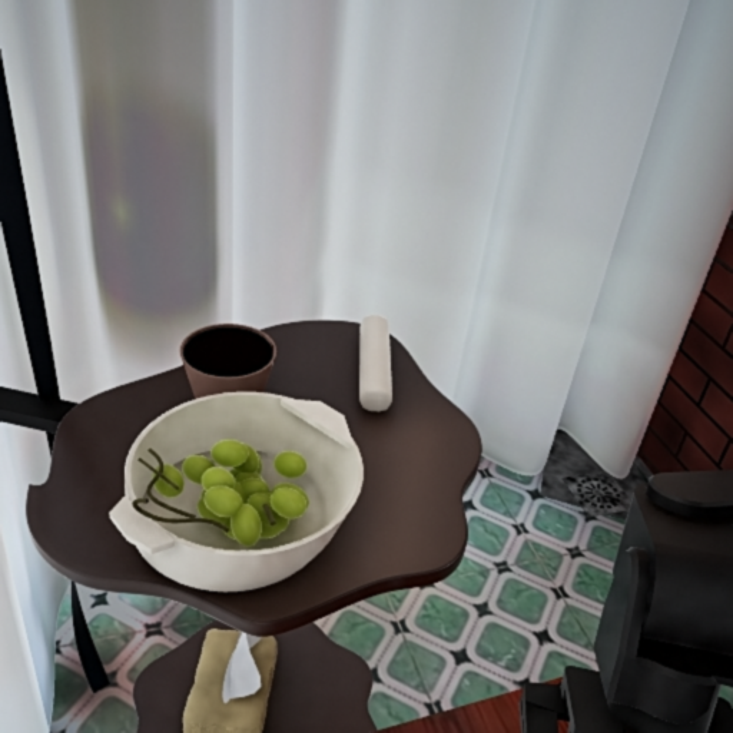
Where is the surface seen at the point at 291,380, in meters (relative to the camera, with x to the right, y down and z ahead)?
(-0.073, 0.013, 0.791)

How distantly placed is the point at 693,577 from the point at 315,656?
71.5 centimetres

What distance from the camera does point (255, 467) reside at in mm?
628

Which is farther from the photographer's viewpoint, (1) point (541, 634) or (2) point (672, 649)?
(1) point (541, 634)

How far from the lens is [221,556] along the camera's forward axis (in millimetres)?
529

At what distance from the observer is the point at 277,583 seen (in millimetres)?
593

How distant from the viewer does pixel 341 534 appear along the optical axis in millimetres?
637

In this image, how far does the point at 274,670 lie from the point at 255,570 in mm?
547

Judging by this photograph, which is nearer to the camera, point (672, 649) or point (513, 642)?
point (672, 649)

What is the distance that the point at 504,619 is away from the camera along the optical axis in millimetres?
1365

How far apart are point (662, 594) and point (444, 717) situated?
0.991 ft

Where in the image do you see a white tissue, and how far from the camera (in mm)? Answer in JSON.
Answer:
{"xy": [245, 680], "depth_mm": 943}

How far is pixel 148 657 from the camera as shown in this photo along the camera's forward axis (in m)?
1.240

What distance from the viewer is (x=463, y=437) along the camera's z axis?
747 millimetres

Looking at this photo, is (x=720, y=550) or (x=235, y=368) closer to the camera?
(x=720, y=550)

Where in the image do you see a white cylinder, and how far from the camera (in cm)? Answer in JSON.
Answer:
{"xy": [378, 364], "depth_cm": 78.0}

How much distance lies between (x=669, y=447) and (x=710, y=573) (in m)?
1.278

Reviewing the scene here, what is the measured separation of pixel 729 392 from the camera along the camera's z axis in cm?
146.7

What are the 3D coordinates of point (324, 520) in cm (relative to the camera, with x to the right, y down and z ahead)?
(-3.3, 12.0, 63.5)
